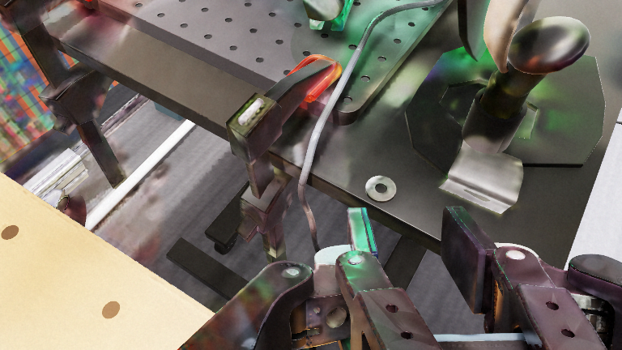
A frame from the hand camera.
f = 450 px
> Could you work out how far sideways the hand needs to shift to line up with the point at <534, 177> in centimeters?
I need to move sideways to line up with the point at <534, 177>, and the move is 10.9 cm to the right.
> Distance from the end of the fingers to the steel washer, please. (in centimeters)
The straight-line distance between the gripper tips and the steel washer is 11.2 cm.
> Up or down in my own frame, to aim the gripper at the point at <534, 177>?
For pointing at the point at <534, 177>, the required vertical shift in the gripper frame is down.
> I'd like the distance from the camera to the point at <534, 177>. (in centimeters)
The z-distance from the camera to the point at <534, 177> is 29.1 cm.
